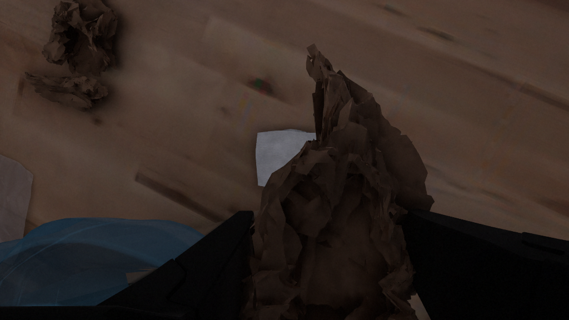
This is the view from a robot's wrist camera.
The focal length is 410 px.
Find the gripper displacement, left-right and up-down in the camera view, that aligns it with the brown crumpled paper ball seen at x=79, y=27. (Unit: mm) Answer in a sentence.
To line the gripper up with the brown crumpled paper ball seen at x=79, y=27, it should move 195 mm left and 41 mm up.
What is the lateral distance, with direction, from the gripper tips to the flat brown crumpled paper seen at x=65, y=92, in mm? Answer in a sentence.
Relative to the jaws, the side-to-side position of the flat brown crumpled paper seen at x=65, y=92 is 220 mm left.
Along the gripper's pointing direction, how far is the fingertip plane from the flat brown crumpled paper seen at x=65, y=92, in mm? Answer in a sentence.
Looking down the gripper's axis, the fingertips are behind the flat brown crumpled paper seen at x=65, y=92 by 286 mm.
Compute the distance along the gripper's forward axis from the finger tips to the brown crumpled paper ball seen at x=79, y=27. (Unit: mm) Answer in a sentence.
For the fingertips to be even with the brown crumpled paper ball seen at x=79, y=27, the arm must advance 280 mm.
